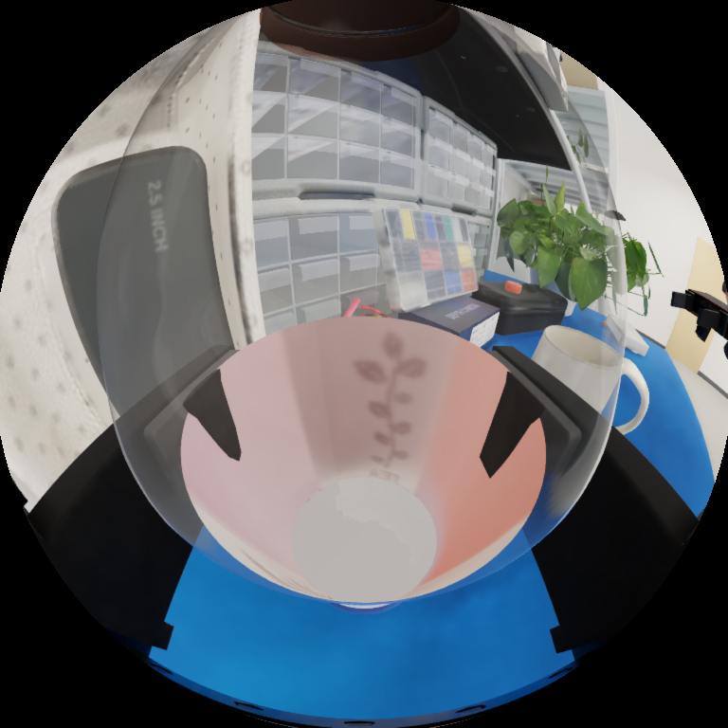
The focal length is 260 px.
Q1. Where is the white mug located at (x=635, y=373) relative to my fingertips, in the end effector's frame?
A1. Right: 196 mm, down: 16 mm, forward: 39 mm.

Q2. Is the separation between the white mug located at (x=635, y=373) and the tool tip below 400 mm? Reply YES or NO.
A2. YES.

